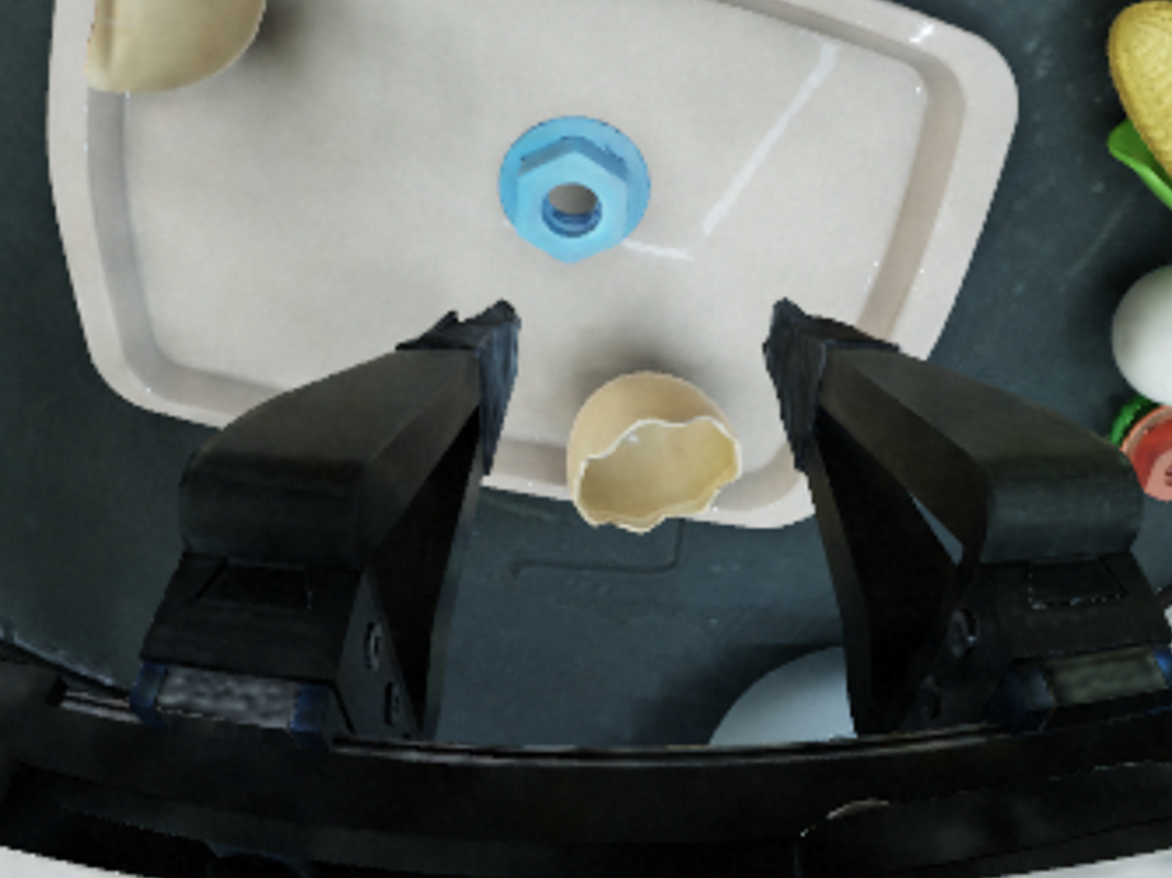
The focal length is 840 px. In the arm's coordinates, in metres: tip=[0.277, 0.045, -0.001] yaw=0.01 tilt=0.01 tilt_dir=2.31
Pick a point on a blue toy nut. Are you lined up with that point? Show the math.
Blue toy nut: pixel (624, 180)
Spot straight below the gripper: (639, 212)
Gap right in the image: about -0.004 m
Gap up in the image: about 0.012 m
Image right, in the arm's axes = (cos(yaw), sin(yaw)) = (cos(0.01), sin(0.01)) = (1.000, 0.010)
Image up, in the arm's axes = (-sin(yaw), cos(yaw)) = (-0.010, 1.000)
Move = gap right * image right + gap up * image up = -0.004 * (1.000, 0.010) + 0.012 * (-0.010, 1.000) = (-0.004, 0.012) m
Target = tip + move = (0.277, 0.045) + (-0.004, 0.012) = (0.273, 0.057) m
Length of the move = sqrt((-0.004)^2 + 0.012^2) = 0.013 m
Lined up (within 0.02 m)? 0.013 < 0.02, so yes
